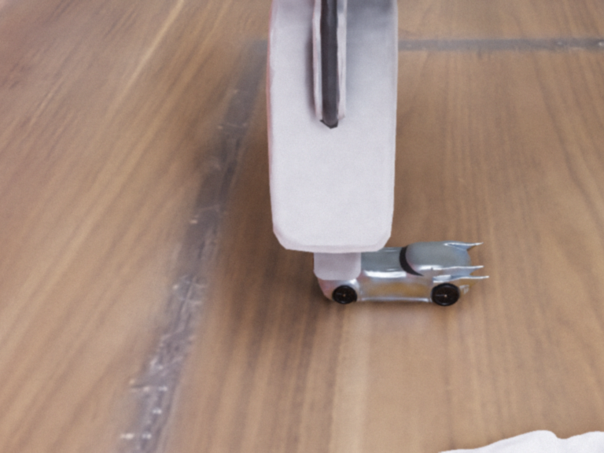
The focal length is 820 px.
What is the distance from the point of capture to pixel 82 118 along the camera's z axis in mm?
528

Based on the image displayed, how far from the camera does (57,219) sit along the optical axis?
44.1 centimetres

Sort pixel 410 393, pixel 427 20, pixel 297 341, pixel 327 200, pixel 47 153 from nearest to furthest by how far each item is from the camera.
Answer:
pixel 327 200
pixel 410 393
pixel 297 341
pixel 47 153
pixel 427 20

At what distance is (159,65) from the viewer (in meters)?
0.58

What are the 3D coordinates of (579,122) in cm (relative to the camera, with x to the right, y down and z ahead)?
(16.7, -6.3, 49.1)

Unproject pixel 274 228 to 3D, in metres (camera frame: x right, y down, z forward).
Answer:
(-0.008, 0.001, 0.242)

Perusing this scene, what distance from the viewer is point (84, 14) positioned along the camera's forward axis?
2.184 ft

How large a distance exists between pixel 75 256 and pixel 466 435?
0.21m

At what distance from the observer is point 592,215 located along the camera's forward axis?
41.8cm

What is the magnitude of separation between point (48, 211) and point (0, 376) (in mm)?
121

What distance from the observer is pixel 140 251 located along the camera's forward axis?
1.359 ft

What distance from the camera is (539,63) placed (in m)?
0.56

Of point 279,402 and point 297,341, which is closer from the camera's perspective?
point 279,402

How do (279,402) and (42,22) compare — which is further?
(42,22)

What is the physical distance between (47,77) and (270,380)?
1.102ft

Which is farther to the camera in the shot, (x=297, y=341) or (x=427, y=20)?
(x=427, y=20)

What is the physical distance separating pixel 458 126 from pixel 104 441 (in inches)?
11.22

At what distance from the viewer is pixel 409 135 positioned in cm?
48.9

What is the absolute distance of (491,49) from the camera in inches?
22.67

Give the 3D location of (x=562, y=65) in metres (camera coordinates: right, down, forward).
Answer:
(0.176, -0.109, 0.550)

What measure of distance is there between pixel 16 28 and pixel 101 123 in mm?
187

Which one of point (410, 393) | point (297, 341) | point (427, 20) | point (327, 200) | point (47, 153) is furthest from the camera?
point (427, 20)

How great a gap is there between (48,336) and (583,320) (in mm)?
239
